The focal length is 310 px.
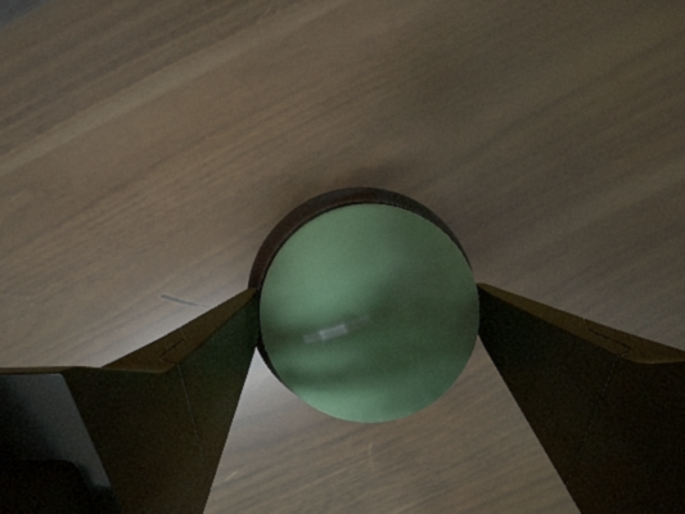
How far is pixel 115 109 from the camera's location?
172 mm

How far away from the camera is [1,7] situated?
16.7 cm

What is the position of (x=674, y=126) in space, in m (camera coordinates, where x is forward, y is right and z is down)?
(0.193, 0.189, -0.075)

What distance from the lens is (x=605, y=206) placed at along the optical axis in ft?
0.629

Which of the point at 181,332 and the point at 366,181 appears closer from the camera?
the point at 181,332

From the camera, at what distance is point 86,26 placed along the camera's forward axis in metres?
0.170

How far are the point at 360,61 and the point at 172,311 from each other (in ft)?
0.594

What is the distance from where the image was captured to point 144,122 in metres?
0.174

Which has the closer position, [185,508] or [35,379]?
[35,379]

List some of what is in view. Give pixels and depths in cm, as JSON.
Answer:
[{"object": "green button", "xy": [338, 280], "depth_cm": 9.0}]

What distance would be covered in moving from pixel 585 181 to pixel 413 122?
105mm

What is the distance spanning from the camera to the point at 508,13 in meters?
0.185

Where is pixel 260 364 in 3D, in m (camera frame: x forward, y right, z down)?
(0.182, -0.049, 0.063)

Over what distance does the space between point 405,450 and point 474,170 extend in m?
0.169

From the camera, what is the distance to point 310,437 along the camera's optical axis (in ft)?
0.606

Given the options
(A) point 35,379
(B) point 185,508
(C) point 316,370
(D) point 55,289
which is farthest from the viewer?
(D) point 55,289

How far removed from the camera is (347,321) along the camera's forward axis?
8.9 cm

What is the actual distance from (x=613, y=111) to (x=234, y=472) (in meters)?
0.304
